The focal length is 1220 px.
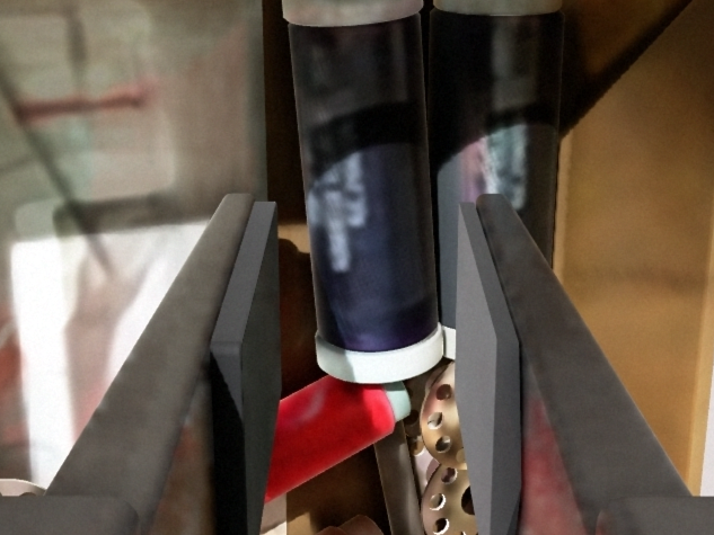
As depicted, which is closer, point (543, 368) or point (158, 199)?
point (543, 368)

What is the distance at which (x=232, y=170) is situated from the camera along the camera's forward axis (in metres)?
0.174

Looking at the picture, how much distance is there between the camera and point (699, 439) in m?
0.166

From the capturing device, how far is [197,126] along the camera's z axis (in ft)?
0.554

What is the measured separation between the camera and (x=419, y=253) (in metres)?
0.175

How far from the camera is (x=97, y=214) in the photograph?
6.53 inches

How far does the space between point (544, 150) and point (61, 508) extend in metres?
0.115

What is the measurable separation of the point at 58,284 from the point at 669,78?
86 millimetres

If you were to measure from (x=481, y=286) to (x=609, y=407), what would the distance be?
0.035 metres

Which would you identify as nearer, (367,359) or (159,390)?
(159,390)

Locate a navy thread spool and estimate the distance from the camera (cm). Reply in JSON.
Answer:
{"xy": [367, 264], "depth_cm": 17.2}

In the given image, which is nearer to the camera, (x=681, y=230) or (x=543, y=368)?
(x=543, y=368)

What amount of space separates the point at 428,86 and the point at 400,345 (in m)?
0.041

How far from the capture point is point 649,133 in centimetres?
16.4

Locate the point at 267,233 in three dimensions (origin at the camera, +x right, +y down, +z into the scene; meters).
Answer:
(-0.011, -0.004, 0.150)

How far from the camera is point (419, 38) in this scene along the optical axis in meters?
0.167

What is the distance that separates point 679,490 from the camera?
0.287 ft

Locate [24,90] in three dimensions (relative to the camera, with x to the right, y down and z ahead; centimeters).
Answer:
(-4.3, -2.3, 15.7)
